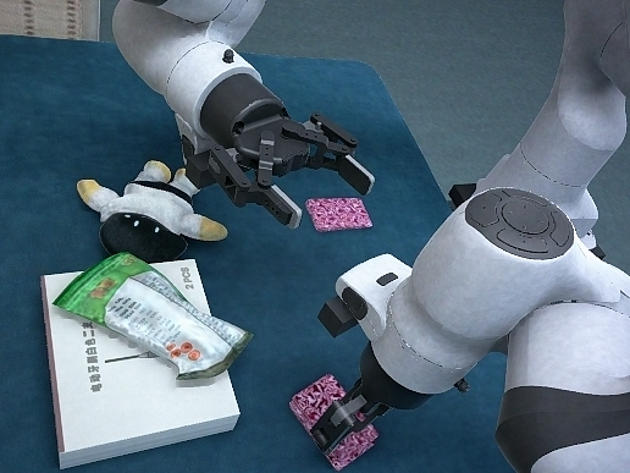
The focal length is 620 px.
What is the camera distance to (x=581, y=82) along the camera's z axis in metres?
0.80

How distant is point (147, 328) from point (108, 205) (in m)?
0.21

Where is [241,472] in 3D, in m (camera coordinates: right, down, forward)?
(-0.075, 0.239, 0.626)

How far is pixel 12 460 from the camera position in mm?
572

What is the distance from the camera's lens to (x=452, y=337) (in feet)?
1.50

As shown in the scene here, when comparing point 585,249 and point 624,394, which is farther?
point 585,249

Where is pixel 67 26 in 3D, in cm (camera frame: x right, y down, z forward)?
(-41.5, -35.2, 102.5)

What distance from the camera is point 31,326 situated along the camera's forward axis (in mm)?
663

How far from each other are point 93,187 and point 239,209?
0.20m

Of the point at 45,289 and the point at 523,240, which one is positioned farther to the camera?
the point at 45,289

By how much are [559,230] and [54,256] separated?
1.871 ft

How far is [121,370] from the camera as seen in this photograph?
618 millimetres

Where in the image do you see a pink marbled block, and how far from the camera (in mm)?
(326,213), 901 mm

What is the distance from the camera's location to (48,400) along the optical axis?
0.62 m

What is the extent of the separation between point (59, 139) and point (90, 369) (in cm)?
38.8

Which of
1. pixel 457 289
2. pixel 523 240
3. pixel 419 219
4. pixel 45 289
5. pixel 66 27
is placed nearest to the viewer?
pixel 523 240

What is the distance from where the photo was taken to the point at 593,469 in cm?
37.1

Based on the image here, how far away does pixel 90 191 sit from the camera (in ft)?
2.54
